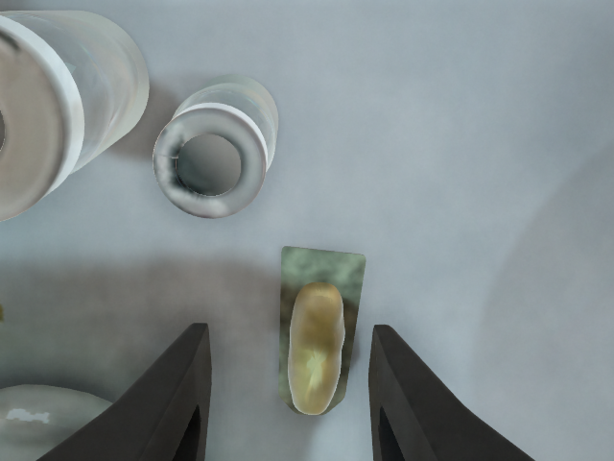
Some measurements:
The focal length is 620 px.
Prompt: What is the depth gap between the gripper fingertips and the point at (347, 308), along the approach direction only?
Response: about 0.8 centimeters

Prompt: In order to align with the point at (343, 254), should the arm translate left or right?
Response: right

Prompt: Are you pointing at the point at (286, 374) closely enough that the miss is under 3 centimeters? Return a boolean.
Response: true

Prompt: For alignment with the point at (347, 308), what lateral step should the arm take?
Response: 1.1 centimeters to the right

